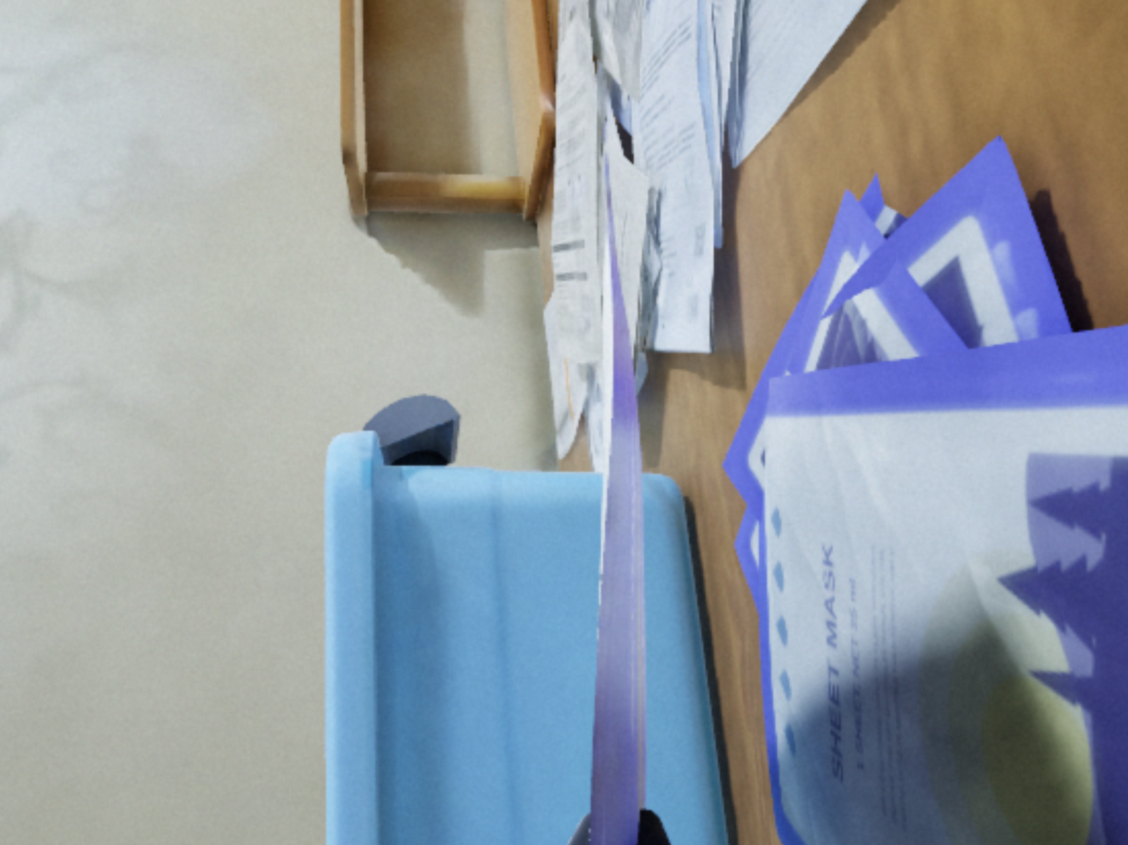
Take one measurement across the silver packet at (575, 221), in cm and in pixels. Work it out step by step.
Physical size ~ 17.3 cm
Opposite edges: (570, 10), (579, 362)
Apparent size = sqrt((579 - 570)**2 + (362 - 10)**2) = 352 px
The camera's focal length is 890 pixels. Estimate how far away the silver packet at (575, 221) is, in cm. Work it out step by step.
Depth = focal length * physical size / apparent size = 890 * 17.3 / 352 = 43.7 cm
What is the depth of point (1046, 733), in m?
0.126
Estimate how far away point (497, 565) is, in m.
0.305
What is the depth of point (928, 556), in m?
0.154
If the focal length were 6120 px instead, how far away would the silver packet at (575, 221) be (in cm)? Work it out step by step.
Depth = focal length * physical size / apparent size = 6120 * 17.3 / 352 = 300.8 cm
